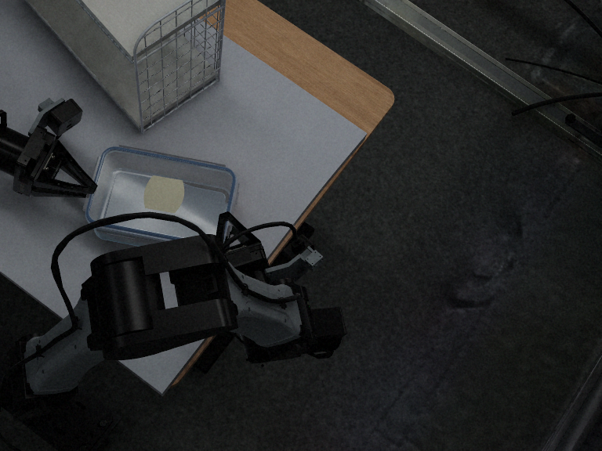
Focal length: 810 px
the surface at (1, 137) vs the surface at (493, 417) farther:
surface at (493, 417)
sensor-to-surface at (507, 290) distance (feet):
6.2
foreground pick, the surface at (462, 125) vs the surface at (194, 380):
surface at (194, 380)
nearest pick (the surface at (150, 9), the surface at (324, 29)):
surface at (150, 9)
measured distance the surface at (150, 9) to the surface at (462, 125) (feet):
3.7
